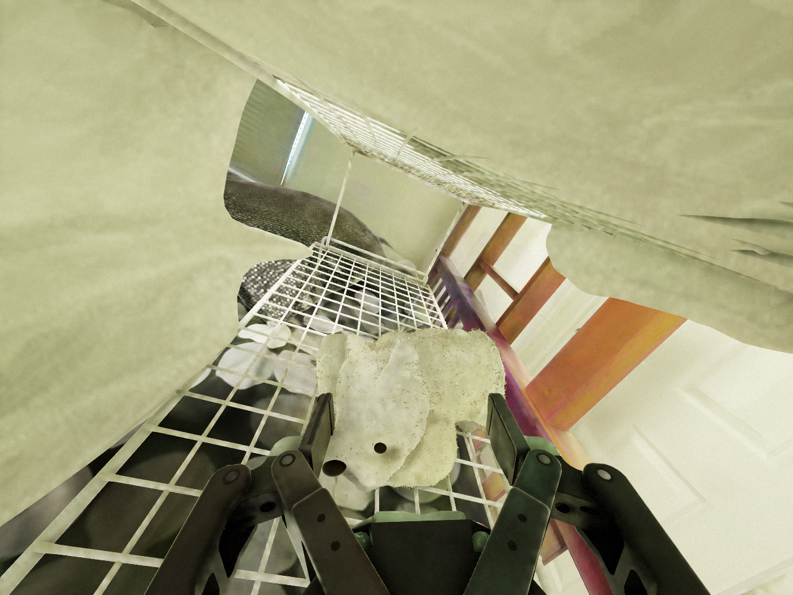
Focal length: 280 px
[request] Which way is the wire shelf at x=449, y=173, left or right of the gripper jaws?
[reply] right
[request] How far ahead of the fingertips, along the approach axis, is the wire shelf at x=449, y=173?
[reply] 164 mm
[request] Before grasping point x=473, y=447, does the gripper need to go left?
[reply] nope
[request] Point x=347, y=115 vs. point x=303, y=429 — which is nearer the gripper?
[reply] point x=303, y=429
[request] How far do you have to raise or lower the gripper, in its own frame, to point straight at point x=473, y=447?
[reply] down: 252 mm
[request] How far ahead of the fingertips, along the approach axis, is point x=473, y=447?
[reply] 192 mm
